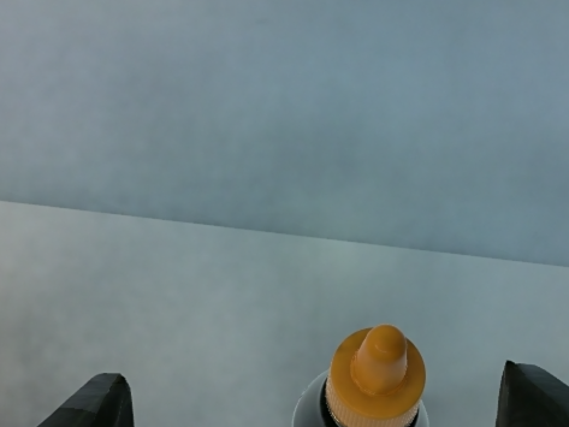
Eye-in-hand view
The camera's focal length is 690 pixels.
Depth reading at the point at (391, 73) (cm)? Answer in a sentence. It's roughly 29.6 cm from the lens.
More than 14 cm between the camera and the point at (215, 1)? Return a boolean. True
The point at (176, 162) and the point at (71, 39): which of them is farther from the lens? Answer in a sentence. The more distant is the point at (176, 162).
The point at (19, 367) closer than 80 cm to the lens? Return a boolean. True
